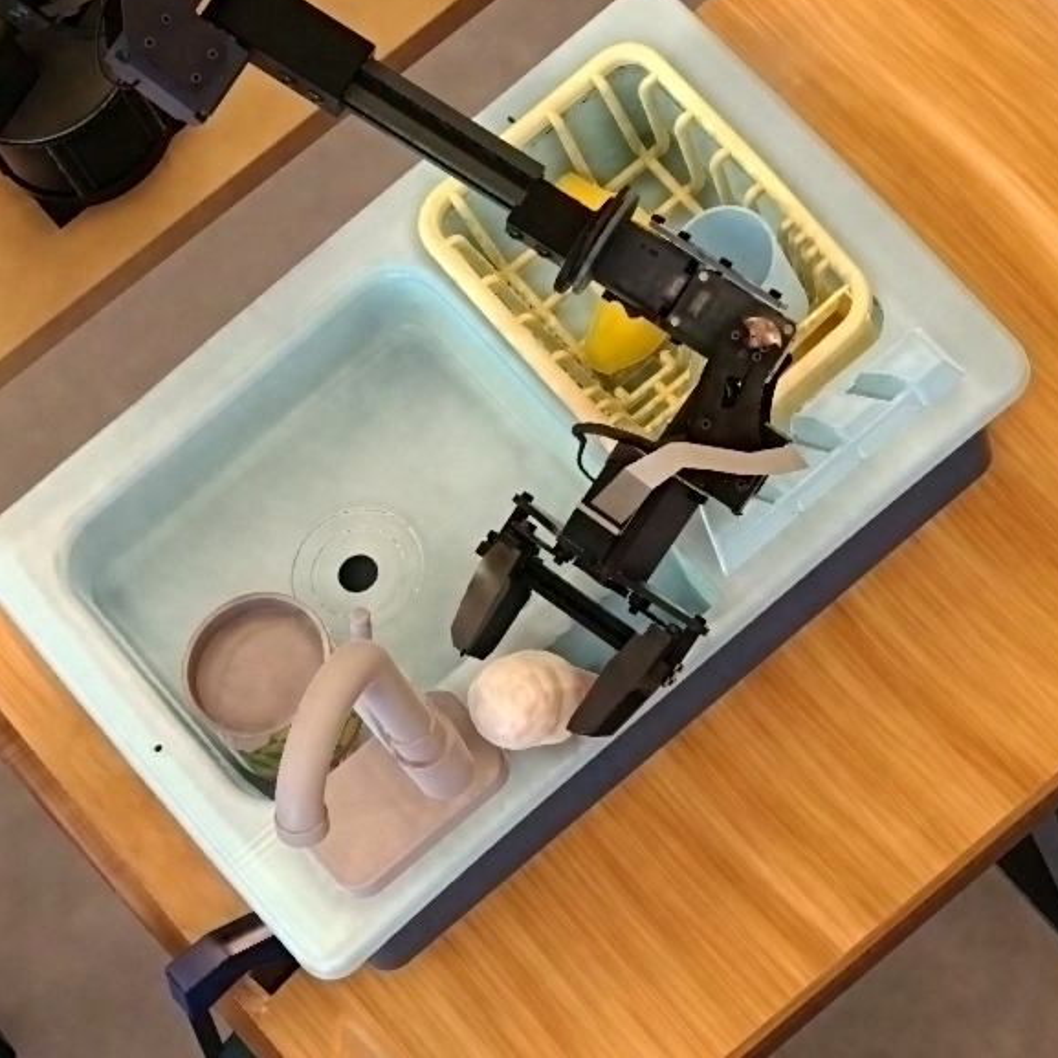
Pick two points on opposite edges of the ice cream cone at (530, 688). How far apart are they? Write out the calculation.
Physical span ≈ 4.5 cm
Edges: (503, 747), (548, 652)
Apparent span = √((548 − 503)² + (747 − 652)²) = 105 px
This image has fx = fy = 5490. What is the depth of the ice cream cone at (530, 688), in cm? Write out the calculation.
Distance = focal length × physical span / apparent span = 5490 × 4.5 / 105 = 235.3 cm
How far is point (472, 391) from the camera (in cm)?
240.8
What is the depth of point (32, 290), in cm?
256.0
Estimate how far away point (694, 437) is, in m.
2.206
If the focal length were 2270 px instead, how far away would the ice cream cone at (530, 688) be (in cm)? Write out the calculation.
Distance = focal length × physical span / apparent span = 2270 × 4.5 / 105 = 97.3 cm
